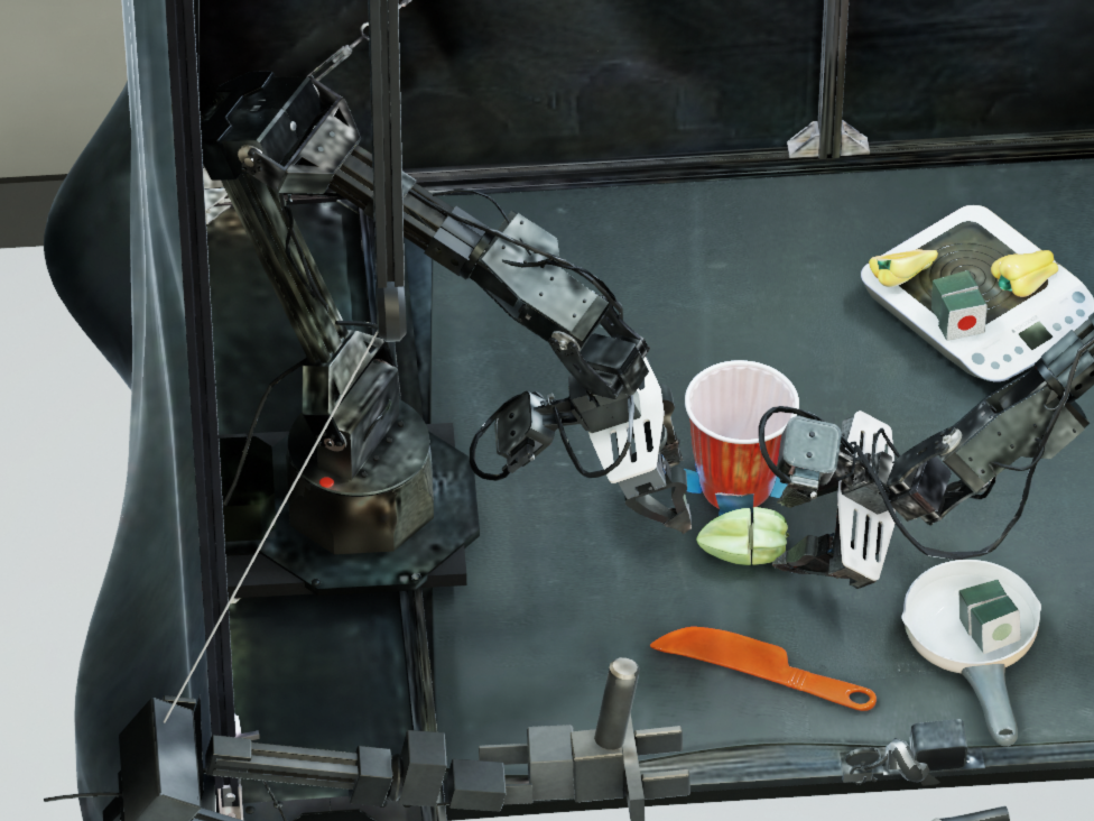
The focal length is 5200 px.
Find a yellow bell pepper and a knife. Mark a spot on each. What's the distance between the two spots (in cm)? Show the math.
Yellow bell pepper: pixel (911, 264), depth ≈ 473.0 cm
Knife: pixel (735, 645), depth ≈ 449.1 cm
Gap in the image plane ≈ 38.0 cm
Depth gap = 473.0 - 449.1 = 23.9 cm
Distance = √(gap in the image plane² + depth gap²) = √(38.0² + 23.9²) = 44.9 cm
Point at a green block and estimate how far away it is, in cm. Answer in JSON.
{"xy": [995, 629], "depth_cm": 447.0}
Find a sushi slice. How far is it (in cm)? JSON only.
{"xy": [961, 322], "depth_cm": 469.5}
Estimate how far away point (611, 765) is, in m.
4.042
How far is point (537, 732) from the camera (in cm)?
405.4
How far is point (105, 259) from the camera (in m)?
4.424
